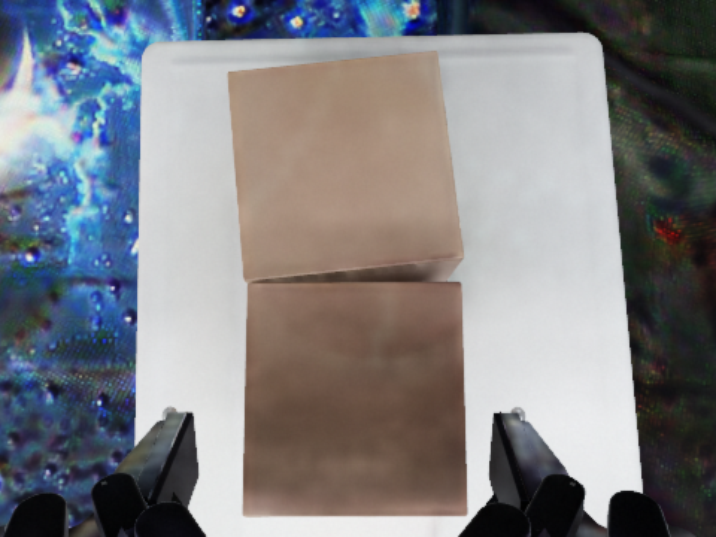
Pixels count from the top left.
The point at (454, 90) further away than the light brown block at (379, 388)?

Yes

The point at (387, 190): more than 0.3 meters from the lens or not?

No

Between the point at (228, 58) and the point at (299, 175), what's closest to the camera?

The point at (299, 175)

Of the two, the point at (578, 440) and the point at (328, 202), which is closest to the camera?

The point at (328, 202)

Tell me the distance from the camera to the point at (393, 60).

About 0.200 meters

Based on this photo, what's the distance between the light brown block at (379, 388) and the point at (393, 60)?

About 0.089 meters

